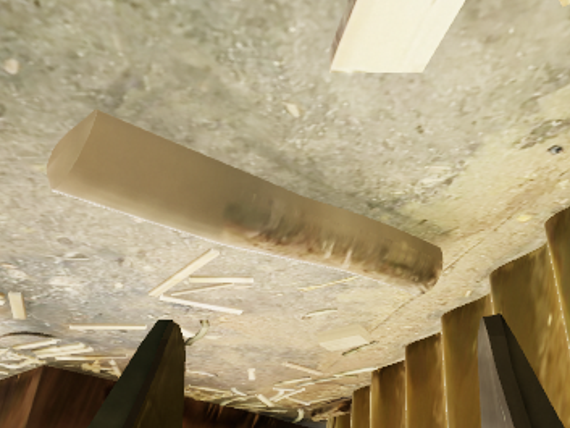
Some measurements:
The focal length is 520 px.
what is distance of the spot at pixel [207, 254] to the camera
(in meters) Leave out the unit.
0.32
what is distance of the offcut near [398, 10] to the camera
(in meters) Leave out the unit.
0.16
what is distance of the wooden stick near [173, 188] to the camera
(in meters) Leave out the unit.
0.22
